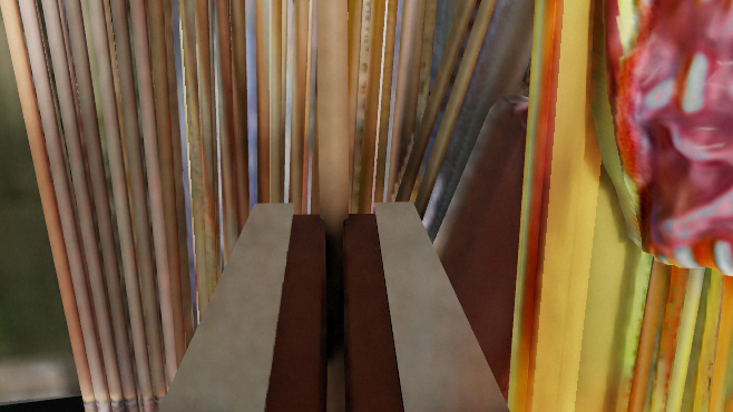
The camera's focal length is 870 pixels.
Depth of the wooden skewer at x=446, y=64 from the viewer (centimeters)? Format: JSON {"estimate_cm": 18.5}
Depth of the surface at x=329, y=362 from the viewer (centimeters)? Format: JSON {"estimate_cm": 8.4}
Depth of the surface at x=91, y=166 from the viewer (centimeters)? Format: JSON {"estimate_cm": 19.1}
